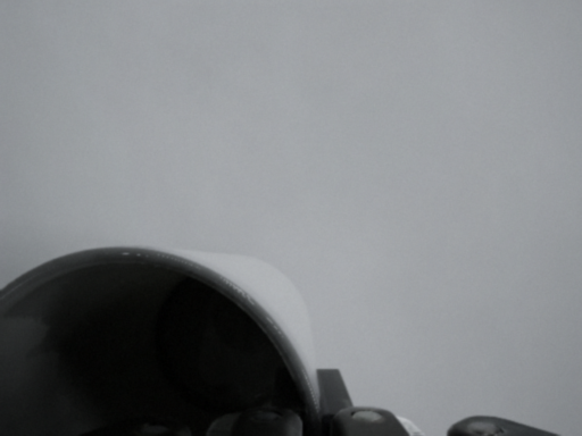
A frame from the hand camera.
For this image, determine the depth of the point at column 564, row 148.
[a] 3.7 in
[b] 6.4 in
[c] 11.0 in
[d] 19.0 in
[d] 19.0 in

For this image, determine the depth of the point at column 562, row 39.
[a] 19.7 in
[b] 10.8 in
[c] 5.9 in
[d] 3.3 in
[a] 19.7 in

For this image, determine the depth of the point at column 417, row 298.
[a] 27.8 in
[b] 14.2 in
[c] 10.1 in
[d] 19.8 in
[b] 14.2 in

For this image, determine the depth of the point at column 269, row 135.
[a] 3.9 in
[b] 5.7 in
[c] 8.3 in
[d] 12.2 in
[d] 12.2 in

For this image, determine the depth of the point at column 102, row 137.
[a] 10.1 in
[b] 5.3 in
[a] 10.1 in

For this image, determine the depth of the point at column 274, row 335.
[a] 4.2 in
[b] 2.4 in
[a] 4.2 in

